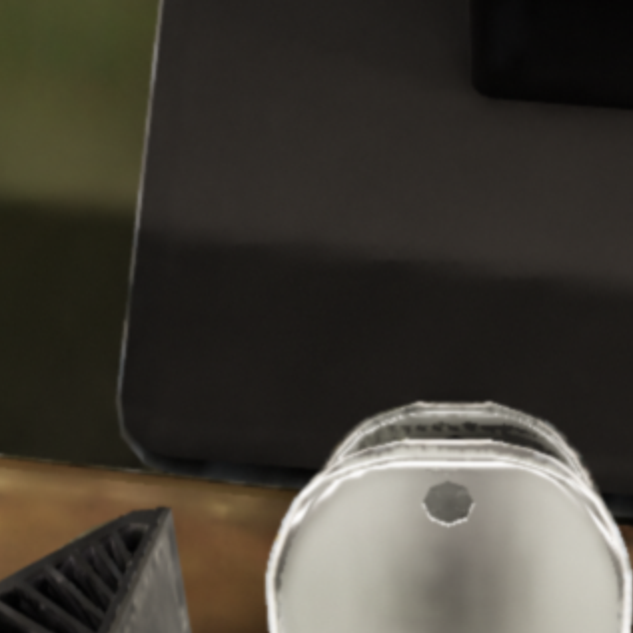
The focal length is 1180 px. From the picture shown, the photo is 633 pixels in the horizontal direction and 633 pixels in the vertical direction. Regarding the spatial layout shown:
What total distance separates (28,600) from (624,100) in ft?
2.192

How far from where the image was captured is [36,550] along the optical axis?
195mm

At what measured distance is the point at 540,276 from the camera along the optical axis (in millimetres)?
744

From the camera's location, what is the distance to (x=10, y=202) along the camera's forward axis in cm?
107.6

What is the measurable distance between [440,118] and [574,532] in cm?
64.1

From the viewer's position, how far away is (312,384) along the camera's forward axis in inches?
29.57

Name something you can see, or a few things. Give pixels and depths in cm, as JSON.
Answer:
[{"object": "silver metal clip", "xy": [422, 604], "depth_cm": 15.7}]

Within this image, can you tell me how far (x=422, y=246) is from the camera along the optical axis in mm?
758

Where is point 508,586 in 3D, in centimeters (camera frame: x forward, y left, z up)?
(15.5, -2.6, -3.6)

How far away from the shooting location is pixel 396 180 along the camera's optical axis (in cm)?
76.8

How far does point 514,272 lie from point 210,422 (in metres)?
0.213

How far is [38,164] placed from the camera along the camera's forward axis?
3.541ft

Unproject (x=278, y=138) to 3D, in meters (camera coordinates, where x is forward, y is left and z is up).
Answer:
(0.784, 0.022, 0.112)

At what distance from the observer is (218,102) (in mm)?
793
